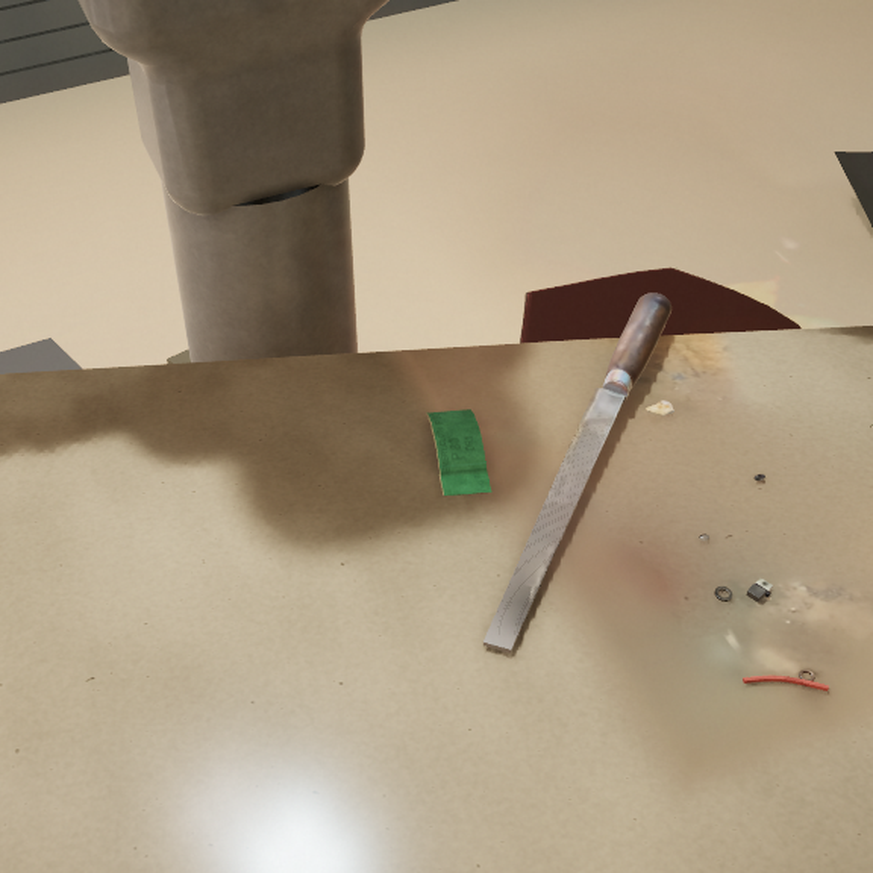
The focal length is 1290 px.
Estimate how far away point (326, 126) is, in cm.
106.8
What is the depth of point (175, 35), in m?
0.957
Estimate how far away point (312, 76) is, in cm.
103.4
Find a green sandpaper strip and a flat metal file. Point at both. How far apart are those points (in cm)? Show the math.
Green sandpaper strip: pixel (464, 438), depth ≈ 102.5 cm
Flat metal file: pixel (616, 378), depth ≈ 103.6 cm
Offset in the image plane ≈ 13.3 cm
Depth offset = 103.6 − 102.5 = 1.1 cm
Total distance = √(offset in the image plane² + depth offset²) = √(13.3² + 1.1²) = 13.3 cm
